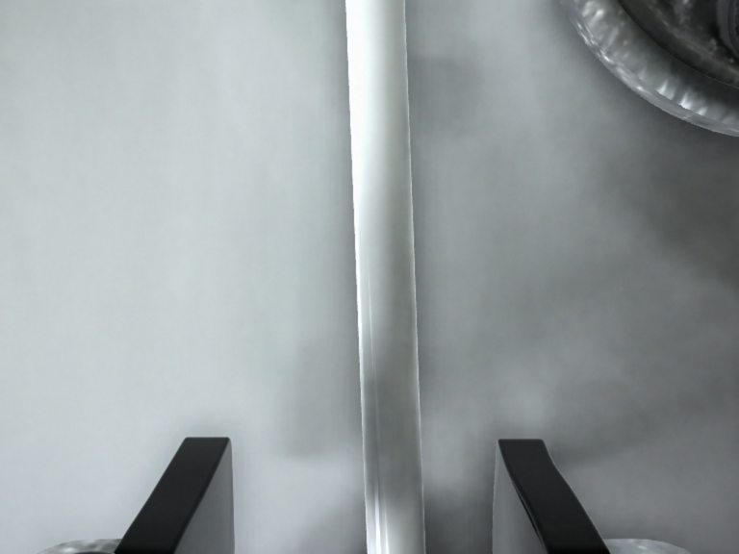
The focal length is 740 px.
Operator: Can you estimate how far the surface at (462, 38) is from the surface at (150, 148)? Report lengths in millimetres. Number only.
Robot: 59
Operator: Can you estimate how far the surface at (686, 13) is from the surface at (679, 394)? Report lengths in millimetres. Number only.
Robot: 67
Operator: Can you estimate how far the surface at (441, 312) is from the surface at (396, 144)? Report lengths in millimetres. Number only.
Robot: 37
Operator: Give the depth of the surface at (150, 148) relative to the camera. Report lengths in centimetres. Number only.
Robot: 13.3
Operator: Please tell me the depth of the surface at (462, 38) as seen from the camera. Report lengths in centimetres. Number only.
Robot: 13.1
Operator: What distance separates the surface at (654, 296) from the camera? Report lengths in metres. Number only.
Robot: 0.135
